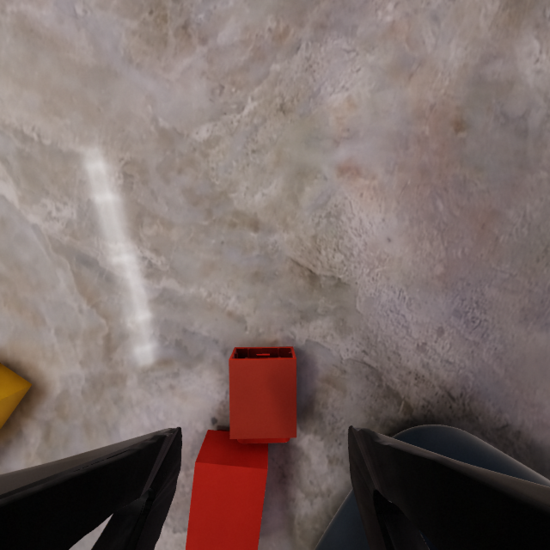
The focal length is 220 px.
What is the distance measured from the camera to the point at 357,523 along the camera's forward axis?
3.84 inches

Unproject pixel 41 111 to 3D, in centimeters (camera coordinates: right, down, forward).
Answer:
(-11.9, -8.4, 11.1)

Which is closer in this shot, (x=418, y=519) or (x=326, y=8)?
(x=418, y=519)

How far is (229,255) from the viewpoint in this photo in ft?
0.380

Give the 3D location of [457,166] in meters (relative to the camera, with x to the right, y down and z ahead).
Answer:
(0.098, -0.058, 0.116)

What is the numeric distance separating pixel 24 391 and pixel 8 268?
0.065m

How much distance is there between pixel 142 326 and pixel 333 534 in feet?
0.464

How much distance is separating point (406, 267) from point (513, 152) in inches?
3.30

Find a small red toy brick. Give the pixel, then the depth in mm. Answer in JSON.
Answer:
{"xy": [274, 392], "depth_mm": 103}

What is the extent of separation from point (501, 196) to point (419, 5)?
10.8 centimetres

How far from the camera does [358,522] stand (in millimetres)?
98

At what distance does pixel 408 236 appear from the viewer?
117 mm

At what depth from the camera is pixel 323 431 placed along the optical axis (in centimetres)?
12.0

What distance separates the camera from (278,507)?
12.1cm

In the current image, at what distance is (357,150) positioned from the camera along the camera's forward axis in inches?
4.53

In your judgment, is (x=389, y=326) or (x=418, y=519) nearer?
(x=418, y=519)

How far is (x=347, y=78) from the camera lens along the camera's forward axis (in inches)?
4.47
